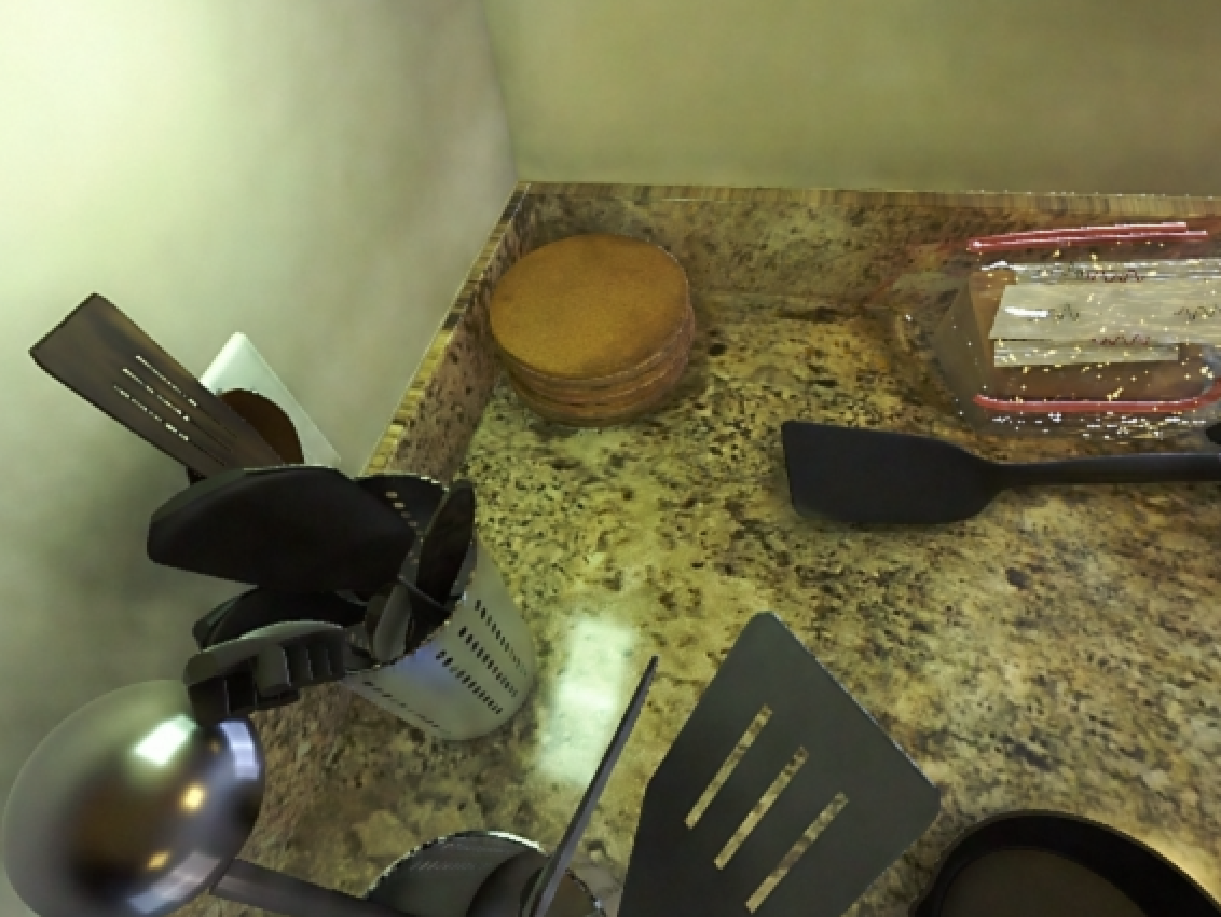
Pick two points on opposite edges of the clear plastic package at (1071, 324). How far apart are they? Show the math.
True size ≈ 15.7 cm
Endpoints: (1071, 229), (1071, 440)
Apparent size = 440 - 229 = 211 px
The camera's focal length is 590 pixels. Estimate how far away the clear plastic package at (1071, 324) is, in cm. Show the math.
Depth = focal length * true size / apparent size = 590 * 15.7 / 211 = 43.9 cm
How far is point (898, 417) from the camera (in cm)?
51.0
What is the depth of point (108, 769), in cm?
18.1
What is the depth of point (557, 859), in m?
0.124
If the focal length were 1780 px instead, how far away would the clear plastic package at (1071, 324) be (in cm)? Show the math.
Depth = focal length * true size / apparent size = 1780 * 15.7 / 211 = 132.4 cm
